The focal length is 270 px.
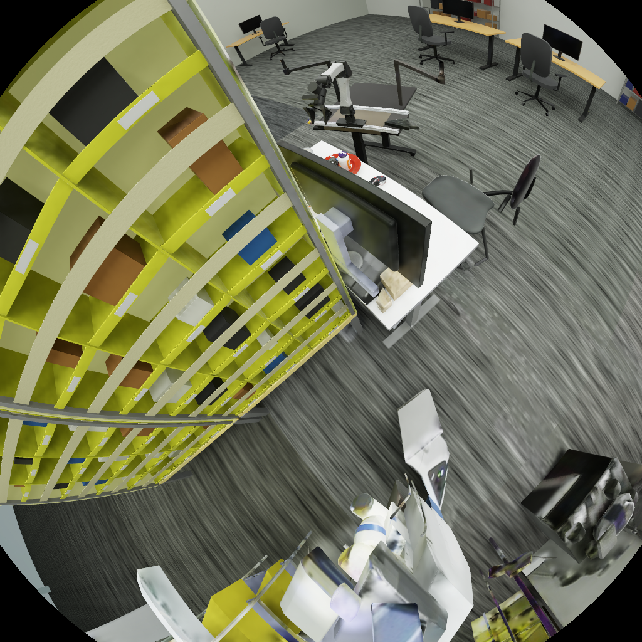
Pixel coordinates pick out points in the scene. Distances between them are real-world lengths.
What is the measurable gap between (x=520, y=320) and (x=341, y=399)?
54.53 inches

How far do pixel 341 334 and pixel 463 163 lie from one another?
2.001 meters

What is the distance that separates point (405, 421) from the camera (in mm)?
1337

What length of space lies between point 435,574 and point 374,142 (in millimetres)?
3152

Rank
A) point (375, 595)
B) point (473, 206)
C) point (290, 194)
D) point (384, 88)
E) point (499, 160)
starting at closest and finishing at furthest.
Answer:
point (375, 595)
point (290, 194)
point (473, 206)
point (384, 88)
point (499, 160)

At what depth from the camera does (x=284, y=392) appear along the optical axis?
185.1cm

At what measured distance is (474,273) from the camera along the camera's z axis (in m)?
1.723

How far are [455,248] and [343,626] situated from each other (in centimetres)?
134.9

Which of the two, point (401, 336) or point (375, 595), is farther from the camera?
point (401, 336)

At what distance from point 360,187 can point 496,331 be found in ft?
4.861

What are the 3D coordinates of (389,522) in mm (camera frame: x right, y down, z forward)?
(251, 744, 780)

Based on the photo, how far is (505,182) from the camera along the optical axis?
184.1cm

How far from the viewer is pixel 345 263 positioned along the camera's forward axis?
103.2 cm

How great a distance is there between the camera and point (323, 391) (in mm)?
1783

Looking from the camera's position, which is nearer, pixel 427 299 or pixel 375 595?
pixel 375 595

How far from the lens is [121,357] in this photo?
653 millimetres

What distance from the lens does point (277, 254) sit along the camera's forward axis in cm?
73.1

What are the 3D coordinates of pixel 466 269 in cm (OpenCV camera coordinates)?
(104.2, -36.7, 172.2)

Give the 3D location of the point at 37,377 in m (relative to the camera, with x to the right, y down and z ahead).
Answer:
(-0.697, 0.139, 0.387)

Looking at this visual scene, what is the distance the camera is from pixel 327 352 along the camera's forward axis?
1854mm

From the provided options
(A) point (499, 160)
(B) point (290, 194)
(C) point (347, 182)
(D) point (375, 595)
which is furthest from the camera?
(A) point (499, 160)

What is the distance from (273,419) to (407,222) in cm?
161.8

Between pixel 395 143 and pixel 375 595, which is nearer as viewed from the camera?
pixel 375 595
